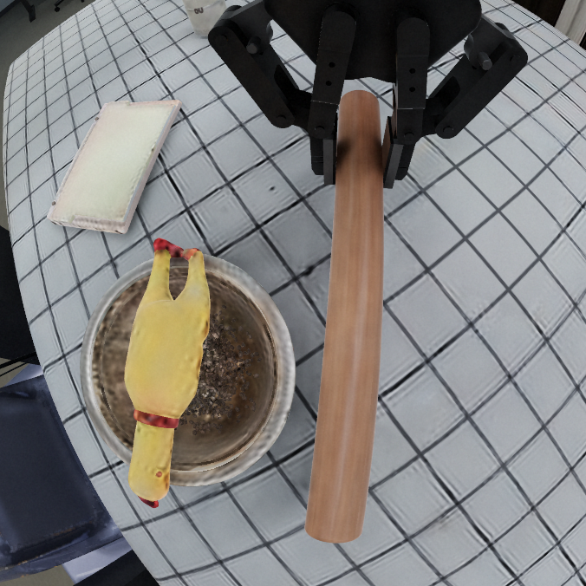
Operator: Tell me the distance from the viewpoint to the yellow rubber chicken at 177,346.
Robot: About 15.2cm.
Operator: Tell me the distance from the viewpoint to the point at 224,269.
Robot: About 19.2cm.
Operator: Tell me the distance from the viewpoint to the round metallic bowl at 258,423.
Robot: About 17.9cm.
